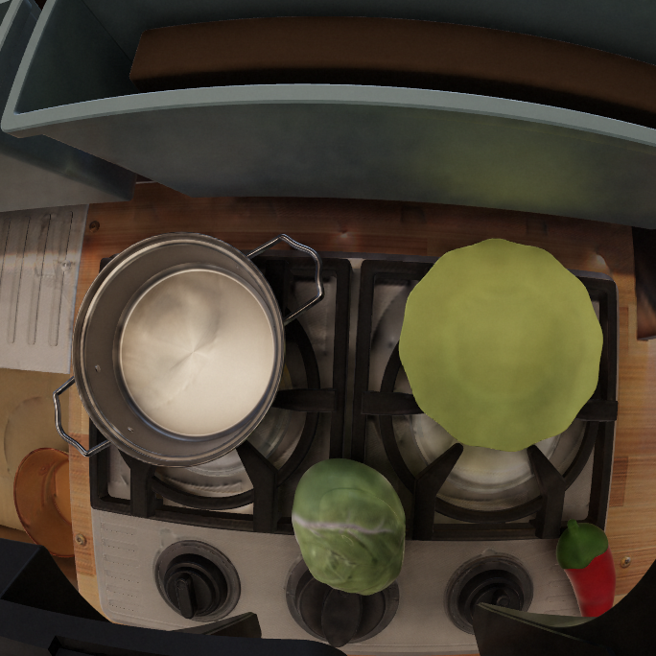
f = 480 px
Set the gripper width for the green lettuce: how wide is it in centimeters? 4.7
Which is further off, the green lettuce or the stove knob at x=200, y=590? stove knob
